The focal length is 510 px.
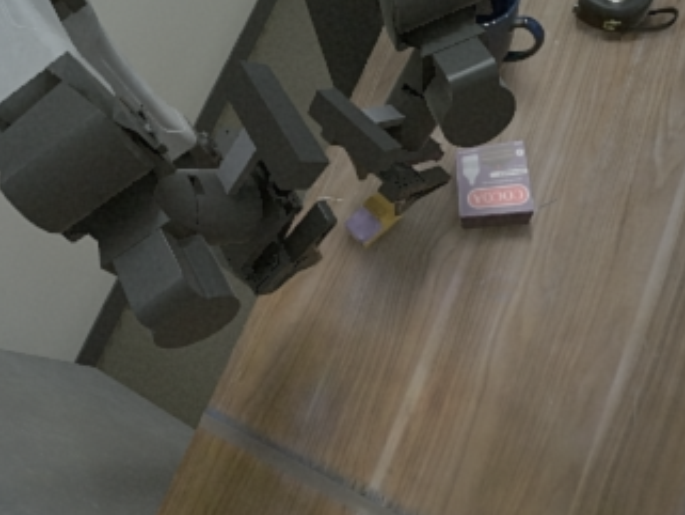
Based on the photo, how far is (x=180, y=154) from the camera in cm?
56.6

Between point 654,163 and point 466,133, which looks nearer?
point 466,133

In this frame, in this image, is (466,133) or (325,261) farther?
(325,261)

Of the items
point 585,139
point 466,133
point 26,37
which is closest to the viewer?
point 26,37

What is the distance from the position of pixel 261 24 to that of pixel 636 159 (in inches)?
65.08

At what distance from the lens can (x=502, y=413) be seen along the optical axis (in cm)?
56.1

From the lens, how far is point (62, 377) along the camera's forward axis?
129.2 cm

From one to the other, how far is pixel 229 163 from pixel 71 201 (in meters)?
0.12

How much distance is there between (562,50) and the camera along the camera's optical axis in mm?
683

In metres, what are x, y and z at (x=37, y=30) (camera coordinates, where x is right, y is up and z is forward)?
(-0.167, 0.124, 0.250)

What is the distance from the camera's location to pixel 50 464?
75.8 cm

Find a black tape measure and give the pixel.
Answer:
(617, 7)

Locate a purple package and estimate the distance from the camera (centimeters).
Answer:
(491, 204), 59.9 centimeters

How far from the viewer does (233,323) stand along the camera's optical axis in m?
1.60

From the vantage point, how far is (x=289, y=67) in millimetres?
1890

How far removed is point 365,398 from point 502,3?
0.49 m

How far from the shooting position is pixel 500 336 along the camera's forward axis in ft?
1.92

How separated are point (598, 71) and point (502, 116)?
0.31 meters

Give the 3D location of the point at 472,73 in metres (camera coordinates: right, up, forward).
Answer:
(0.091, 0.137, 0.399)
